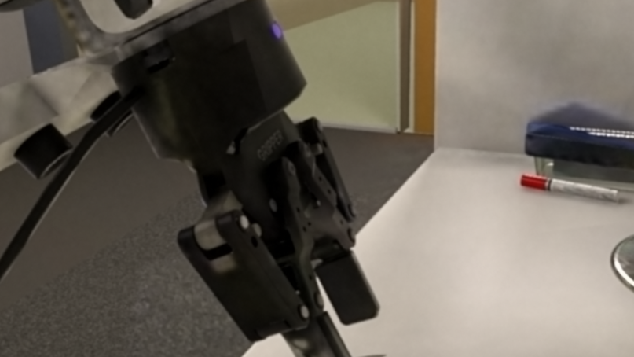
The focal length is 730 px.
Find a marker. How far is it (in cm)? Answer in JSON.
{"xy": [610, 196], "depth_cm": 92.1}
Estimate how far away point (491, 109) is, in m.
1.11
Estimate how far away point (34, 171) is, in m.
0.32
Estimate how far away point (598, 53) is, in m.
1.02
